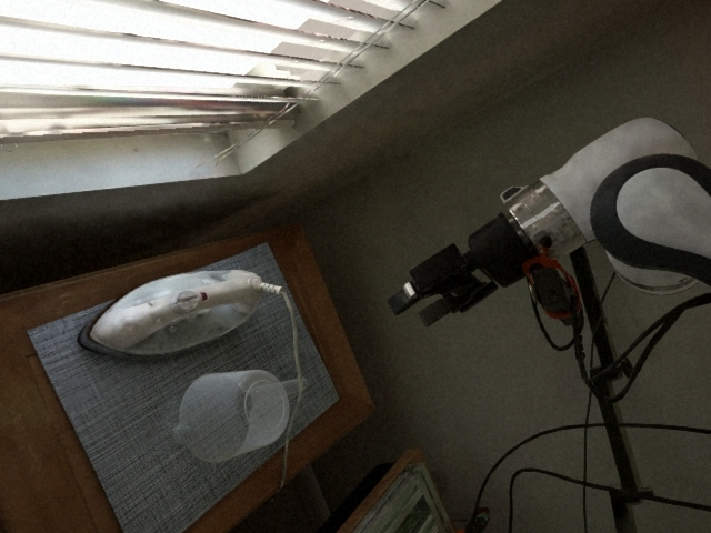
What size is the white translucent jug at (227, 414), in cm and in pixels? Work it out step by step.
Physical span ≈ 15.8 cm
Opposite edges: (181, 404), (285, 427)
Span in pixels = √((285 - 181)² + (427 - 404)²) = 107 px
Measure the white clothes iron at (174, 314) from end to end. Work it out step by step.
Physical span ≈ 27.1 cm
Opposite edges: (76, 341), (277, 286)
Span in pixels = √((277 - 76)² + (341 - 286)²) = 208 px
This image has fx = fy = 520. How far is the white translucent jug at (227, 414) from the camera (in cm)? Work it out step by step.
Depth = focal length · physical span / span in pixels = 520 · 15.8 / 107 = 76.8 cm
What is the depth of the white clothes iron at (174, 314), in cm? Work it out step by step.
Depth = focal length · physical span / span in pixels = 520 · 27.1 / 208 = 67.8 cm
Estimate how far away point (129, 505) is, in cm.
67.3
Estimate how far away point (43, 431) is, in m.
0.63
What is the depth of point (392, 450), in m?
1.44
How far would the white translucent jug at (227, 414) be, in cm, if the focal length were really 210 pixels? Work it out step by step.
Depth = focal length · physical span / span in pixels = 210 · 15.8 / 107 = 31.0 cm
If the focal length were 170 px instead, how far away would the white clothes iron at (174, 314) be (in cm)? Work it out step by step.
Depth = focal length · physical span / span in pixels = 170 · 27.1 / 208 = 22.1 cm
